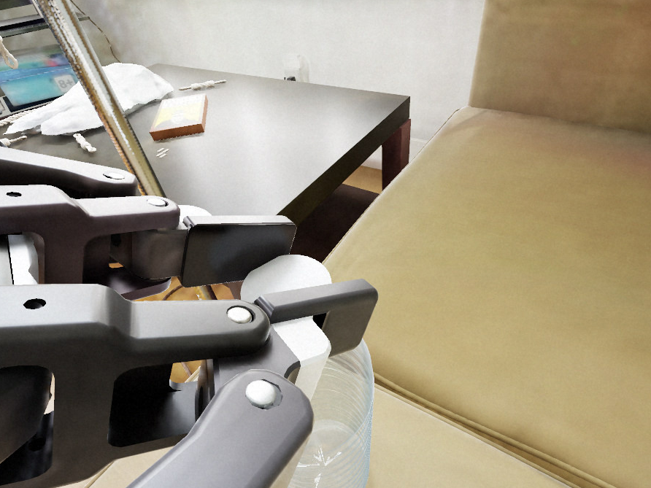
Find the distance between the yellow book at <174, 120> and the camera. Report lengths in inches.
30.4 inches
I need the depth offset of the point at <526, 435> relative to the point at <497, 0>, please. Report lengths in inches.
-13.4 inches
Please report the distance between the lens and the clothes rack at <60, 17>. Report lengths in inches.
12.0 inches
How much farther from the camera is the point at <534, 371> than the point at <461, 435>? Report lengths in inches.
1.6 inches
